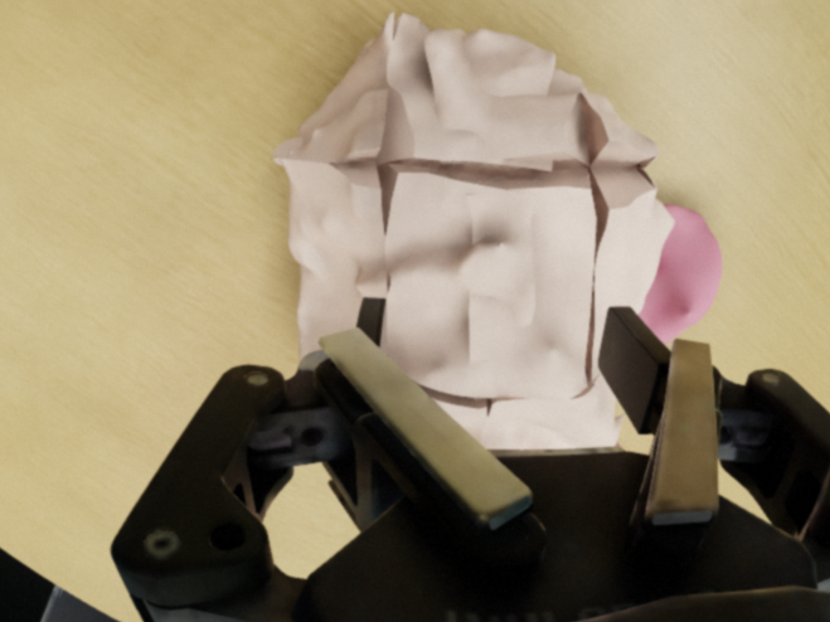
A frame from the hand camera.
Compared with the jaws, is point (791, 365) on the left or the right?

Pretty sure it's right.

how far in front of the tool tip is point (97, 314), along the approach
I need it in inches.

I'd say 5.5 inches.

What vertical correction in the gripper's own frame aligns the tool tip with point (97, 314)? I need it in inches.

The gripper should go 2.8 inches down.

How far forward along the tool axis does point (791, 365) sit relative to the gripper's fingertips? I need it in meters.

0.144 meters ahead.

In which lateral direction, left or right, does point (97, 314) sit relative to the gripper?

Left!

